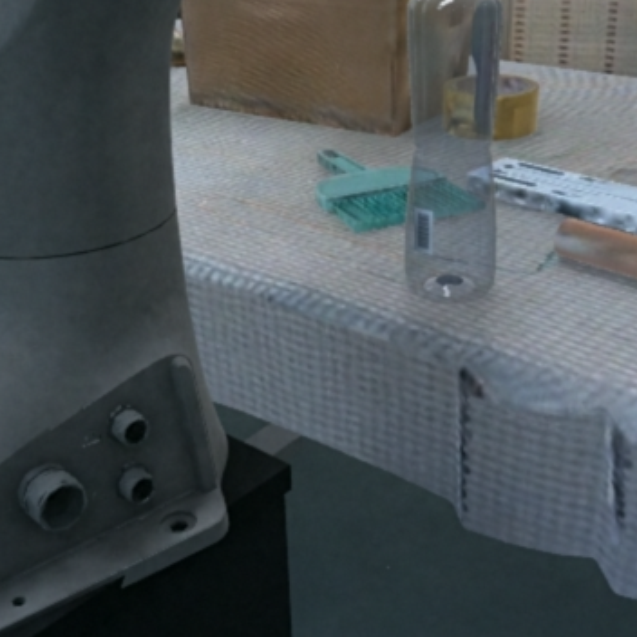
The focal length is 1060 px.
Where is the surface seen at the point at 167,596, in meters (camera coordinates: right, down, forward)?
(-0.072, 0.132, 0.521)

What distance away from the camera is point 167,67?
45.7cm

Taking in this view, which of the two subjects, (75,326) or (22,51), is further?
(75,326)

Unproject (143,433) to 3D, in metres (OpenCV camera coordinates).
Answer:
(-0.076, 0.050, 0.468)

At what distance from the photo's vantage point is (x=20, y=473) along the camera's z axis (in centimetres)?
44.8

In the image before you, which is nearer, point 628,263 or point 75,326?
point 75,326

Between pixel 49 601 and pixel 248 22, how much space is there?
81.9 cm

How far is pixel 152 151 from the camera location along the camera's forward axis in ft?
1.50

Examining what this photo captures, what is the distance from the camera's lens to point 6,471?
17.45 inches

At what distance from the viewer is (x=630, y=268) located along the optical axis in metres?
0.74

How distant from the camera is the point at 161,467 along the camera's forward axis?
49.7 cm

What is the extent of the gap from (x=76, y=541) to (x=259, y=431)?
1405mm

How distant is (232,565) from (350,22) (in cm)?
67.3

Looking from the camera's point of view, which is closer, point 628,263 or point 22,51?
point 22,51

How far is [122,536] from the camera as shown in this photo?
48.9 cm

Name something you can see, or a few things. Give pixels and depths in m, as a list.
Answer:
- small teal brush (386, 194): 0.916 m
- clear water bottle (453, 250): 0.712 m

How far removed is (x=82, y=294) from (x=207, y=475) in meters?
0.11

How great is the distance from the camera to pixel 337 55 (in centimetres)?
109.1
